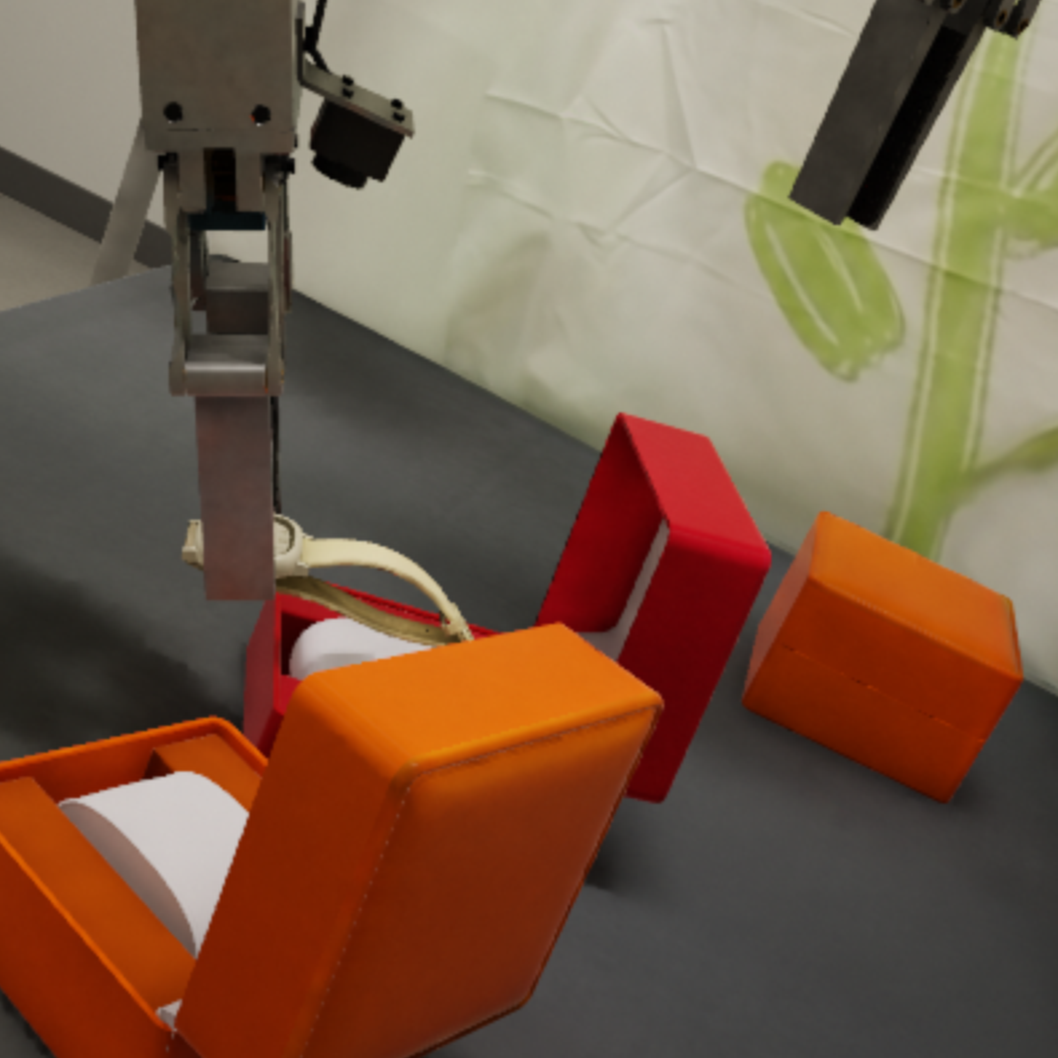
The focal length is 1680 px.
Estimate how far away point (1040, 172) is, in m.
0.85
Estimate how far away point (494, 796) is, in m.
0.37
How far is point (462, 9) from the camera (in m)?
0.94
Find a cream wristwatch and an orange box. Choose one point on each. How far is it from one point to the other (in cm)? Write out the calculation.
Cream wristwatch: pixel (287, 561), depth ≈ 53.9 cm
Orange box: pixel (419, 842), depth ≈ 35.8 cm
Offset across the image ≈ 7.9 cm
Depth offset = 53.9 − 35.8 = 18.1 cm
Straight-line distance = √(offset across the image² + depth offset²) = √(7.9² + 18.1²) = 19.7 cm
